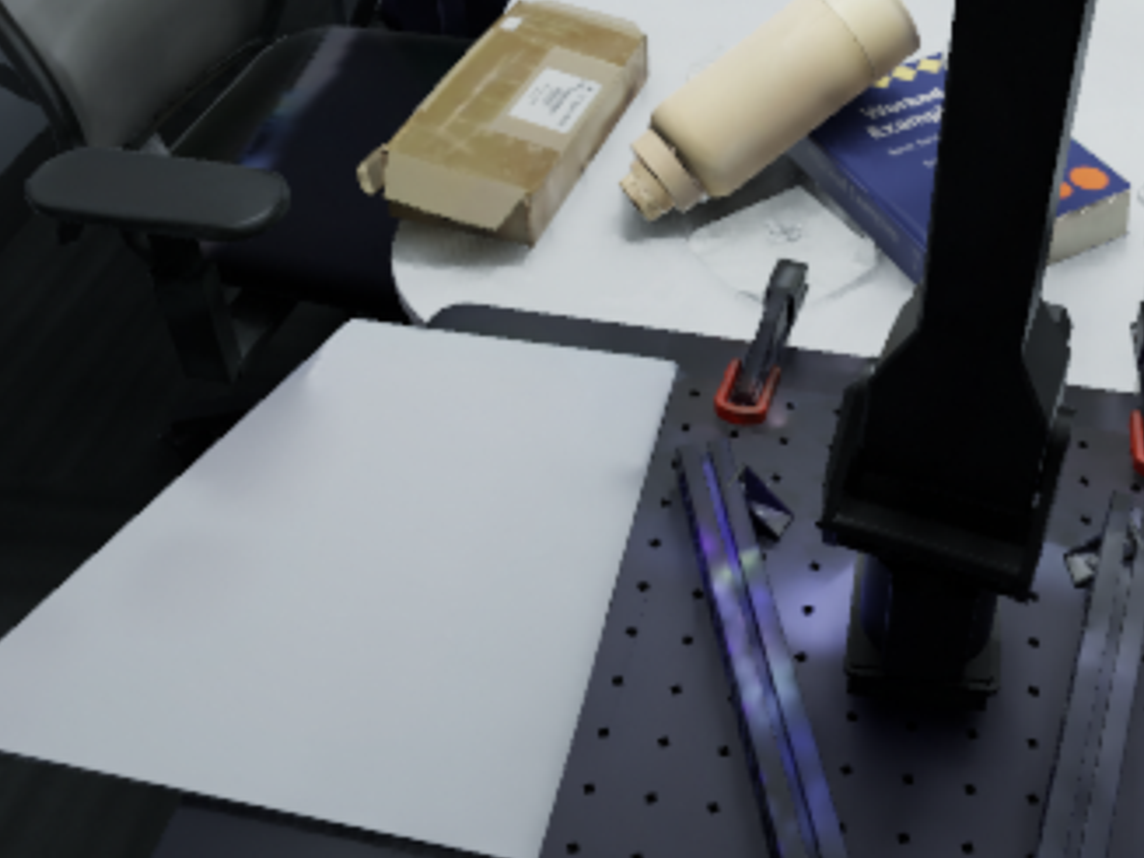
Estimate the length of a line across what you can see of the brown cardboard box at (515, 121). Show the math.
True size ≈ 14.6 cm
Edge pixels: (454, 64), (580, 181)
Size in pixels = √((580 − 454)² + (181 − 64)²) = 172 px
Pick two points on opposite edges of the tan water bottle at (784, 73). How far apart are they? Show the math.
True size ≈ 8.8 cm
Edge pixels: (752, 31), (821, 122)
Size in pixels = √((821 − 752)² + (122 − 31)²) = 114 px
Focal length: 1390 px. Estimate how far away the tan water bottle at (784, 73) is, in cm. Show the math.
Depth = focal length × true size / size in pixels = 1390 × 8.8 / 114 = 107.3 cm
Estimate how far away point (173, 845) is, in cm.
54.6
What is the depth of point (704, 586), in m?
0.629
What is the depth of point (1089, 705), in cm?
56.8
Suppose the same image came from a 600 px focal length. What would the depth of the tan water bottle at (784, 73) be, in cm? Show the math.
Depth = focal length × true size / size in pixels = 600 × 8.8 / 114 = 46.3 cm
